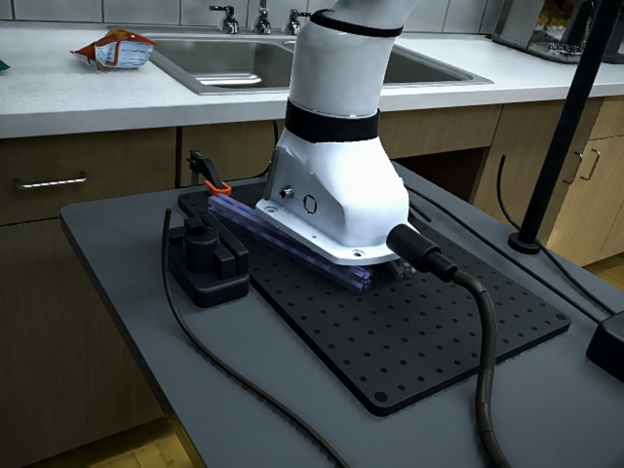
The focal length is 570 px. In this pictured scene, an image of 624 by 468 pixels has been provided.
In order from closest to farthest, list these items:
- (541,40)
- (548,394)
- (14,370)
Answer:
(548,394)
(14,370)
(541,40)

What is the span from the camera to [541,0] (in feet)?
6.110

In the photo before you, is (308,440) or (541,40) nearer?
(308,440)

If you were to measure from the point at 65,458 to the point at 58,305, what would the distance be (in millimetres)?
484

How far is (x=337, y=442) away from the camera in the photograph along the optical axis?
478 millimetres

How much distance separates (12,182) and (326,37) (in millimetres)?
581

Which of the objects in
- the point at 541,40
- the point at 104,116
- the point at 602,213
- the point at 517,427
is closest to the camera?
the point at 517,427

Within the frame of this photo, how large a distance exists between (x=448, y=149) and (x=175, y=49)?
0.734 meters

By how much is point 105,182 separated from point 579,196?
165.7cm

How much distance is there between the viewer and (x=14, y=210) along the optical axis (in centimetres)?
92.4

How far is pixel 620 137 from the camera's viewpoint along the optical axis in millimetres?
1972

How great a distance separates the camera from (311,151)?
66.5 cm

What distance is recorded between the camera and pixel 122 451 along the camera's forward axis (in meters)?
1.360

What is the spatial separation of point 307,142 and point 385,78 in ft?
3.756

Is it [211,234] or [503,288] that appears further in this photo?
[503,288]

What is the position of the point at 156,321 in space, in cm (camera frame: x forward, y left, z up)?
(58.5, 16.0, -9.0)

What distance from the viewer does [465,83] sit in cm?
140.5

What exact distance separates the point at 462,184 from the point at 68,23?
1132mm

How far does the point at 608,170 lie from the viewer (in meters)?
2.040

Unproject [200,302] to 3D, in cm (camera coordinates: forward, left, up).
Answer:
(60.6, 11.9, -7.3)

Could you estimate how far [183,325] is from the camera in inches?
22.30

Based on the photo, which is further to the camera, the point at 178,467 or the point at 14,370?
the point at 178,467

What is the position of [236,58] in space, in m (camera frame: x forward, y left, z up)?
(1.521, 0.202, 0.470)
